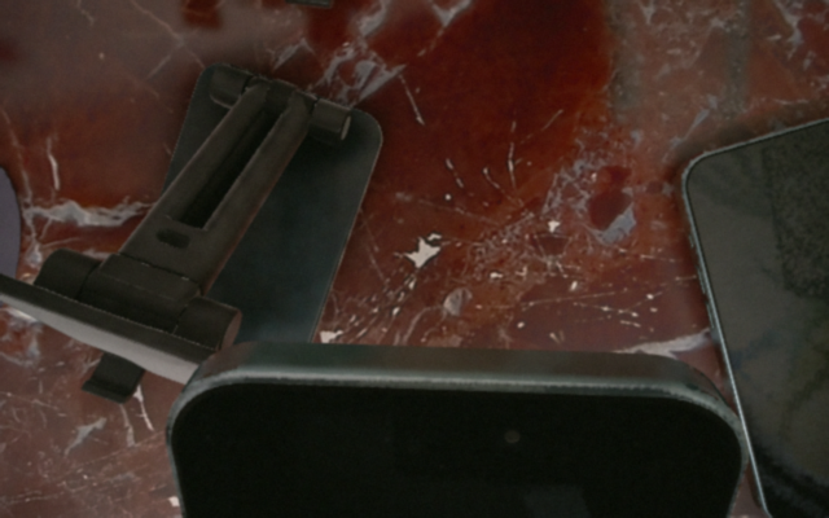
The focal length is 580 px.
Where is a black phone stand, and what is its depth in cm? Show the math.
Pixel: (284, 218)
Edge pixels: (94, 370), (356, 108)
Span in pixels = √((356 - 94)² + (370 - 108)²) = 371 px
True span ≈ 13.6 cm
Distance from the camera = focal length · true span / span in pixels = 580 · 13.6 / 371 = 21.3 cm
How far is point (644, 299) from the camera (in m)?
0.226
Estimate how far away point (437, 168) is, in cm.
22.5
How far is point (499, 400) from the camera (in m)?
0.066
